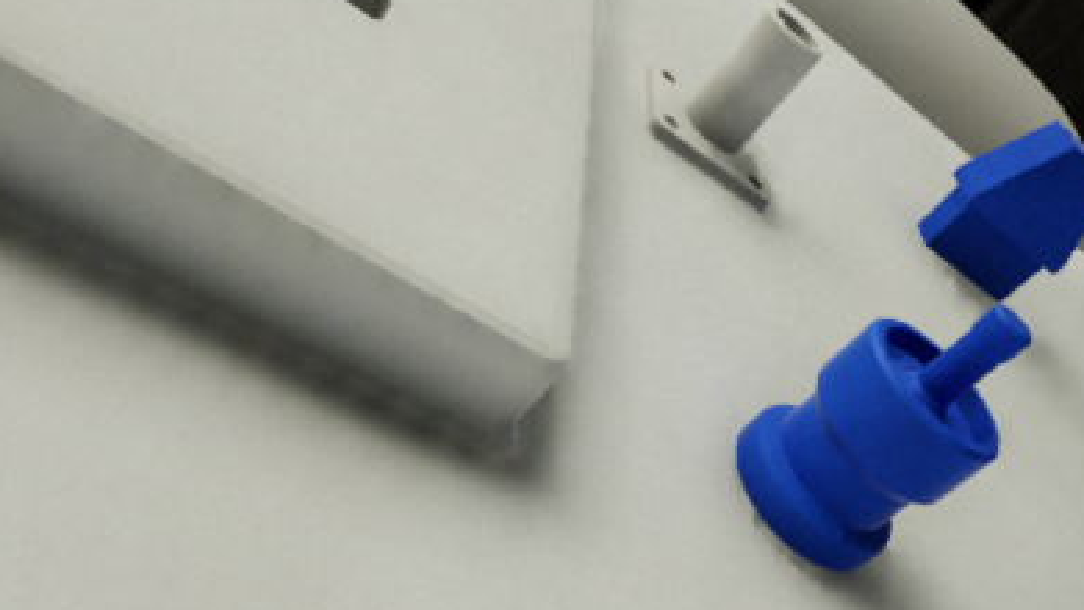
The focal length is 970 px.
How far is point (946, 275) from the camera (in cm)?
15.0
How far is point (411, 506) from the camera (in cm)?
5.2
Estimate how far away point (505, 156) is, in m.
0.066
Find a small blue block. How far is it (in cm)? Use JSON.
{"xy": [1002, 231], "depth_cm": 15.0}
